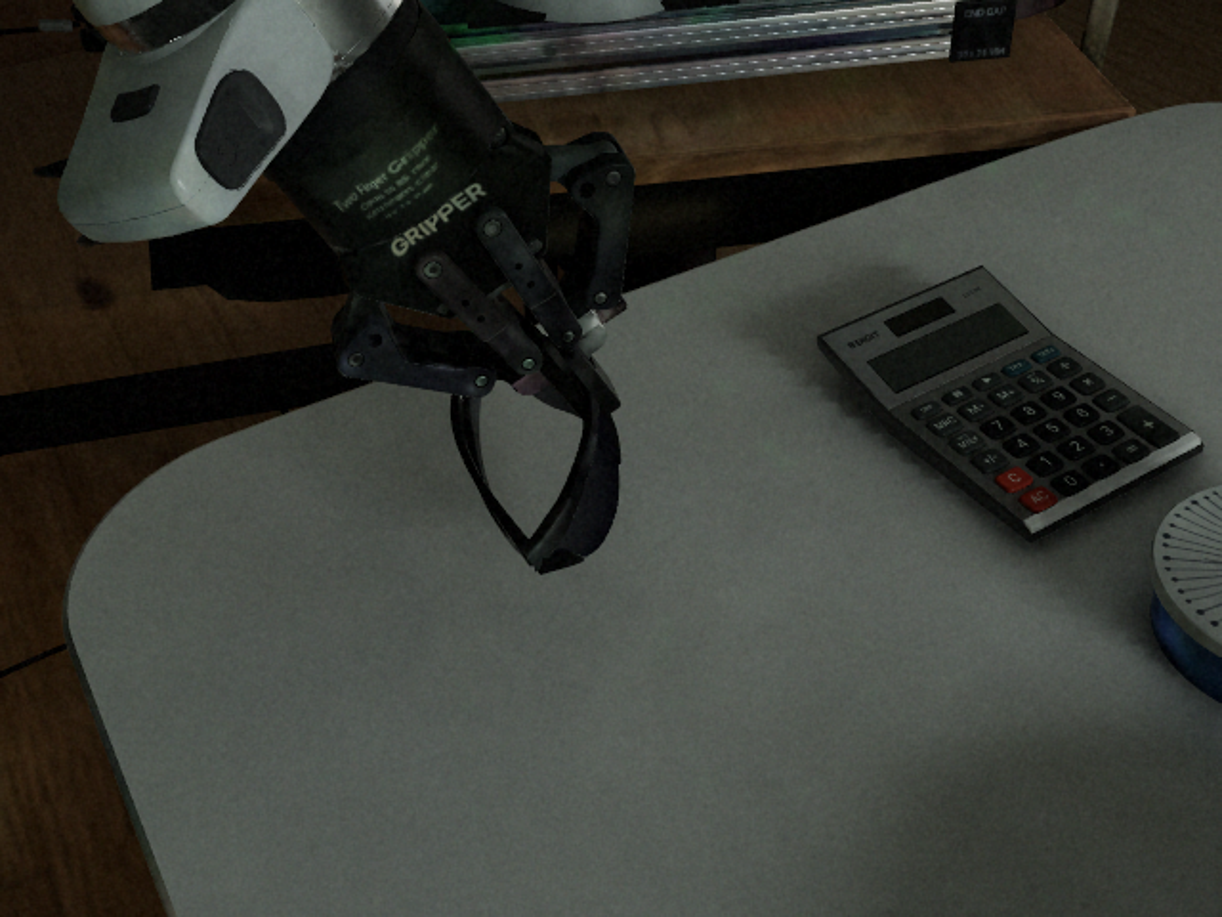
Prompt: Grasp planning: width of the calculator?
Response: 142 millimetres

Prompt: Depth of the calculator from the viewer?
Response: 630 millimetres

